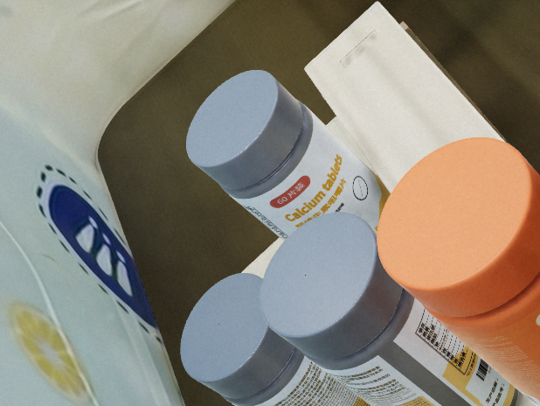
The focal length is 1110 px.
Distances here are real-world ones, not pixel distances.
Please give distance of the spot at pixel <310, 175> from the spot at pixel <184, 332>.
approx. 0.089 m
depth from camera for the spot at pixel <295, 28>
approx. 0.846 m
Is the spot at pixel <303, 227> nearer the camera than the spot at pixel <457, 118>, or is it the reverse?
the spot at pixel <303, 227>
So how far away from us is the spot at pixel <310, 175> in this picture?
approx. 0.484 m
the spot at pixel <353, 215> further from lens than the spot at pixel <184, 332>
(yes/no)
no
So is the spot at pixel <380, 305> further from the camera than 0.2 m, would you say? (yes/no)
yes
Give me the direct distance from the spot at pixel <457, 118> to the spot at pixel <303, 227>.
approx. 0.119 m
